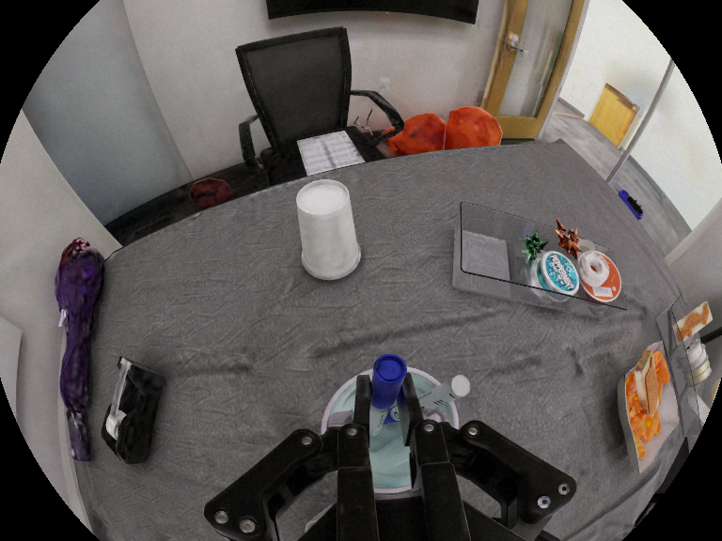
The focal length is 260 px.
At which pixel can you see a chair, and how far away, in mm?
(320, 67), 822 mm

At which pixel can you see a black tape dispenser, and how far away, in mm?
(136, 400), 232 mm

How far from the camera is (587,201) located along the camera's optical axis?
1.574 feet

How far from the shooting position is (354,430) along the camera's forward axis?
0.304 ft

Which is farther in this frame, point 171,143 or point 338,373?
point 171,143

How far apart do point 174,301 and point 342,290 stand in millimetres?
277

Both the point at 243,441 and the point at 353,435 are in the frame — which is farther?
the point at 243,441

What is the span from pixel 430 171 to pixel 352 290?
0.309m

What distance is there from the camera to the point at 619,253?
39.5 centimetres

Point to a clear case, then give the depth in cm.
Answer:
(489, 267), 36.9 cm

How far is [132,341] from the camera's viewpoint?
0.301 m

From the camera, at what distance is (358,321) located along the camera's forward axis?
33.0 cm

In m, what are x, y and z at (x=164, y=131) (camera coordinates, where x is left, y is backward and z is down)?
(1.186, -1.094, -0.839)

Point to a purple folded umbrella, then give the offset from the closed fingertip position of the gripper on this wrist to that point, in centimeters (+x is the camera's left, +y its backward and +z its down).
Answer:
[74,283], offset (54.5, -12.9, -4.4)

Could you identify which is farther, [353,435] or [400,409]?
[400,409]

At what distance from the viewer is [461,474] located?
86 millimetres

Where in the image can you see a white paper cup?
(330, 211)

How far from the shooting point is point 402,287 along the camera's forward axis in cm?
35.7

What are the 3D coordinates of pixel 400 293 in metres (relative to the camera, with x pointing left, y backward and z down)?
(-0.055, -0.352, 0.032)

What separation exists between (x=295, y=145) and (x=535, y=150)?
3.016 ft

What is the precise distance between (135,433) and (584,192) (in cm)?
104.1

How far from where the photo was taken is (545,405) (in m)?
0.259
